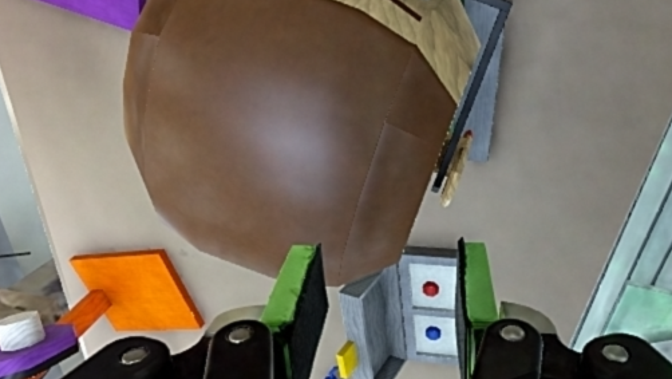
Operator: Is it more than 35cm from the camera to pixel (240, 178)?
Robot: No.
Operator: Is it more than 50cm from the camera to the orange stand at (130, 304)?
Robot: Yes.
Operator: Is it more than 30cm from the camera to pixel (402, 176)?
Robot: No.
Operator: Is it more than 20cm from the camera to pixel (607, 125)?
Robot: Yes.
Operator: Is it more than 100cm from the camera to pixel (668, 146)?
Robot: No.
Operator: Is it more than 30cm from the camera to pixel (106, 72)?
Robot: Yes.
